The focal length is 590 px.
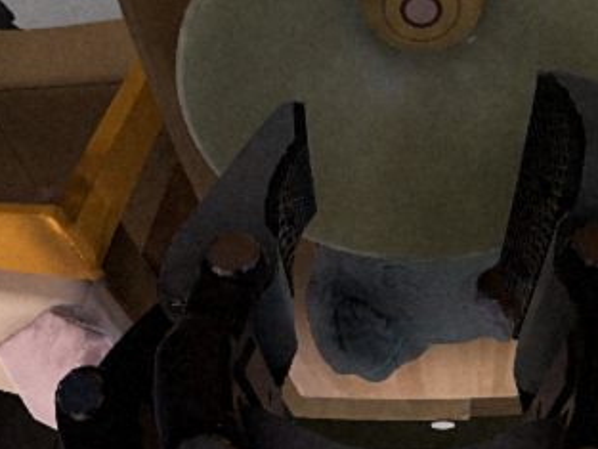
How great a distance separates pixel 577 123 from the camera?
81mm

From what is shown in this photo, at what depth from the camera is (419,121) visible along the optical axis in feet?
0.610

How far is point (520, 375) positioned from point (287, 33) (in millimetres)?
116

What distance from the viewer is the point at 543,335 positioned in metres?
0.088

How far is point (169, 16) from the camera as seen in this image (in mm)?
197

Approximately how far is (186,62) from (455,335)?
22.1cm

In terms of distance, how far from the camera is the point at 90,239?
837 millimetres

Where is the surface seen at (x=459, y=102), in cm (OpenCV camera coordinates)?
(5.2, -3.9, 18.2)

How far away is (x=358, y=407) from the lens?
4.168ft

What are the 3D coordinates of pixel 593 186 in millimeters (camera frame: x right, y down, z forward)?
(42, -5, 77)

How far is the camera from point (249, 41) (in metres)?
0.156

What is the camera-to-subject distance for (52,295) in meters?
0.854

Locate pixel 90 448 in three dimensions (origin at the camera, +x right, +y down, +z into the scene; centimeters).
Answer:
(-3.0, 3.2, 7.7)

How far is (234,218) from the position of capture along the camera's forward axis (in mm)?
102
